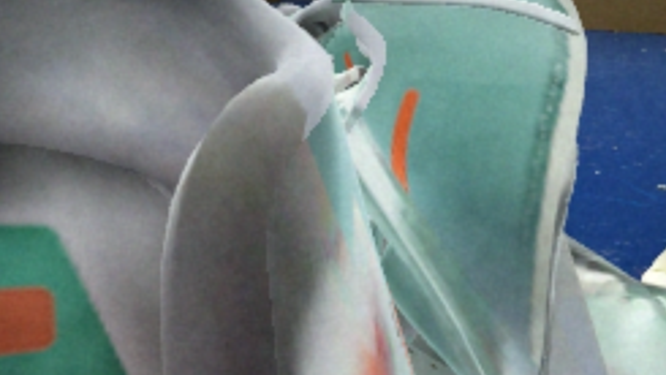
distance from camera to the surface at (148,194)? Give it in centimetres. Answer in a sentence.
The surface at (148,194) has a depth from the camera of 13.6 cm.
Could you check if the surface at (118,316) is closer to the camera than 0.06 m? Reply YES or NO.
NO
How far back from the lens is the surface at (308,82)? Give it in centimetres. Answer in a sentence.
The camera sees the surface at (308,82) at a depth of 6.9 cm.
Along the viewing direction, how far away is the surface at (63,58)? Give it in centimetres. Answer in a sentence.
From the viewpoint of this photo, the surface at (63,58) is 10.9 cm away.
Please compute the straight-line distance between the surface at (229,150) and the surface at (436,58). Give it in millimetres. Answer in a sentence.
The straight-line distance between the surface at (229,150) and the surface at (436,58) is 179 mm.
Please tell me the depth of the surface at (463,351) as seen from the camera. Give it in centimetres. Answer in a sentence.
The z-distance from the camera to the surface at (463,351) is 24.9 cm.
